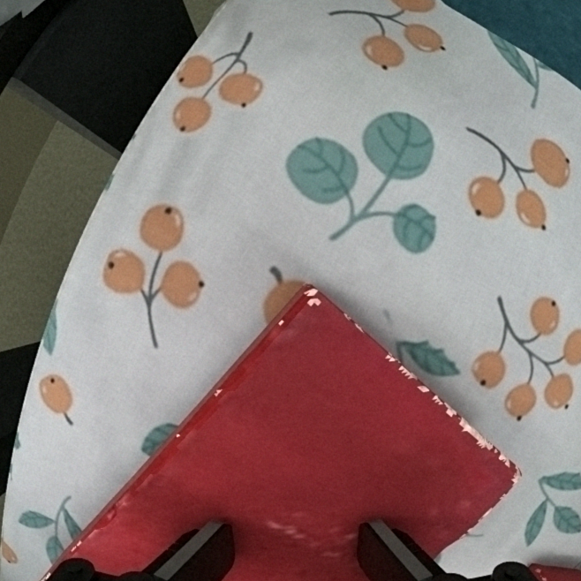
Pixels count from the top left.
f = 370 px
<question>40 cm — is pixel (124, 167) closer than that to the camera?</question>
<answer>Yes</answer>
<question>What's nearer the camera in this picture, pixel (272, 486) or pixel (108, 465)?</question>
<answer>Pixel (272, 486)</answer>
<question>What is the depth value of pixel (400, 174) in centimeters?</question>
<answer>Approx. 15.9 cm</answer>
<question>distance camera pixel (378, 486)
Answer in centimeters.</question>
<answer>Approx. 11.5 cm</answer>
